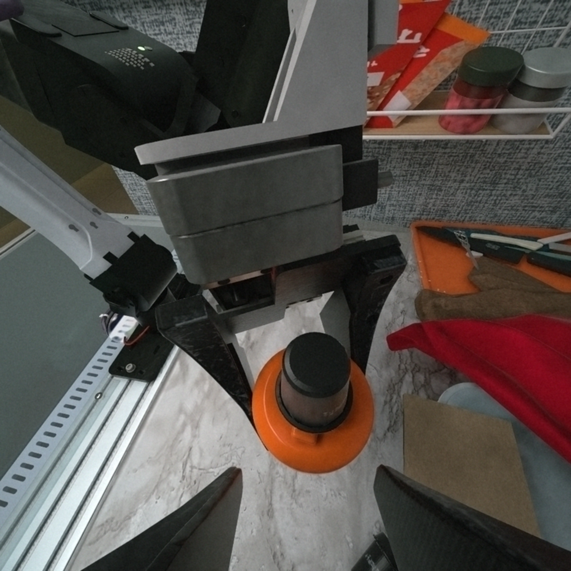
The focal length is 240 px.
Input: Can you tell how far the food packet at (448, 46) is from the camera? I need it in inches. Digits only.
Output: 11.8
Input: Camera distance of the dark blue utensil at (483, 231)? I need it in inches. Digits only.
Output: 19.4
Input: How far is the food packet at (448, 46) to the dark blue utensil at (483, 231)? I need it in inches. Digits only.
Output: 13.1
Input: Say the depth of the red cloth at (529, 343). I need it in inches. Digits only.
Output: 10.1
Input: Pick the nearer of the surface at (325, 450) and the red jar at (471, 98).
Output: surface at (325, 450)
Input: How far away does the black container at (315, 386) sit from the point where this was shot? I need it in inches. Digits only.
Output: 3.3
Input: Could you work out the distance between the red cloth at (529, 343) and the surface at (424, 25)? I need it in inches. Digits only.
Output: 15.1
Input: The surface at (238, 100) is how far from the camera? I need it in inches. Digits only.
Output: 4.9
